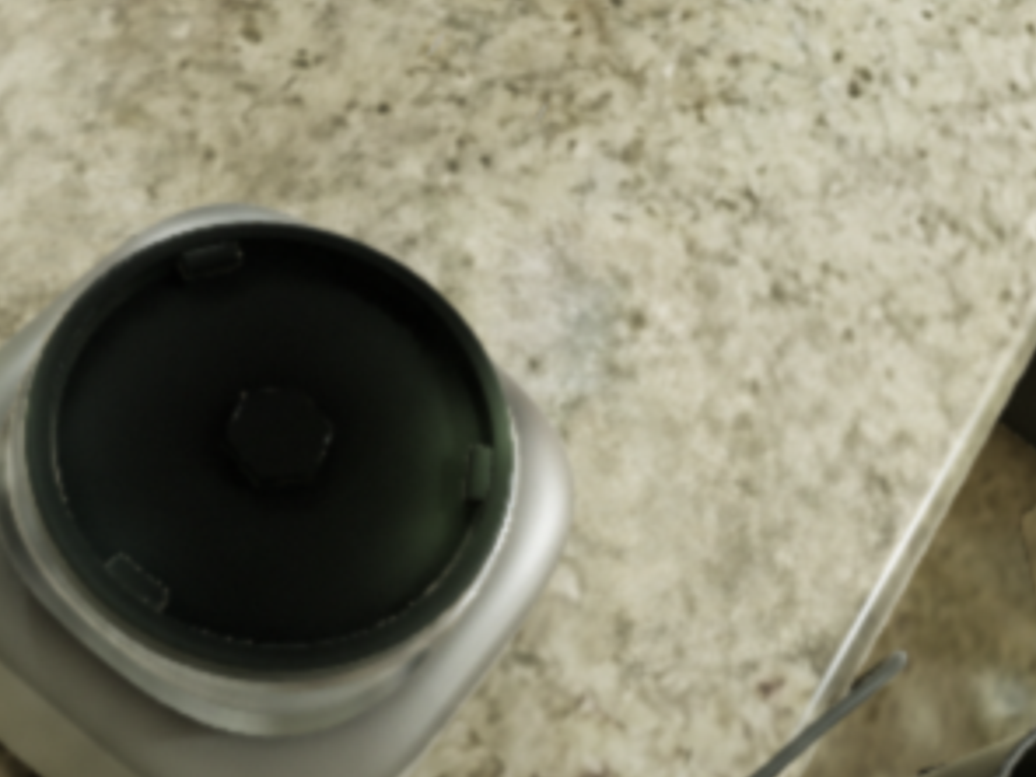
Prompt: For a two-finger grasp, how wide is the grey kitchen appliance at <281, 453>? Measure in cm. Reply in plain English.
Response: Around 15.4 centimetres across.

Prompt: what is distance of the grey kitchen appliance at <281, 453> to the camera
Measure in cm. Reply in plain English.
Response: Approximately 36.7 centimetres.

